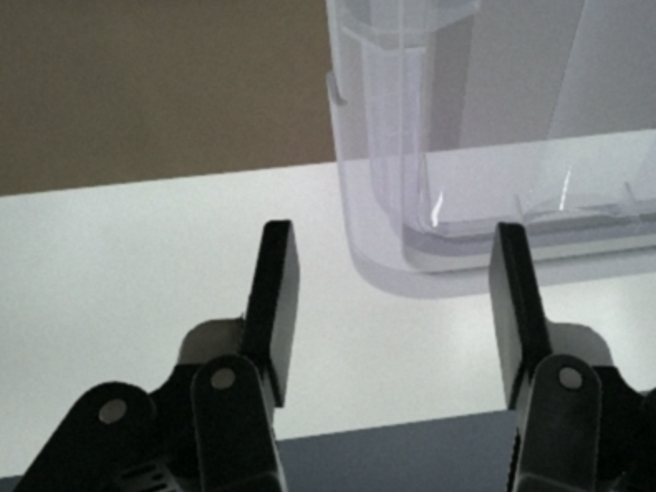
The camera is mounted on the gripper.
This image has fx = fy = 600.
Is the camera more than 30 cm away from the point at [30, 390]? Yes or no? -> Yes
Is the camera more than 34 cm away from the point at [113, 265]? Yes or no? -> Yes
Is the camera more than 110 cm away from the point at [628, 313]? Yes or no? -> No
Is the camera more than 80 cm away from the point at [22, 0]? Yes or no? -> No
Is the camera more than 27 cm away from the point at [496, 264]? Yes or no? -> No
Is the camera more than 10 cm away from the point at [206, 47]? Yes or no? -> Yes
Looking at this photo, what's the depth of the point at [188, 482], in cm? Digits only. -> 11.1
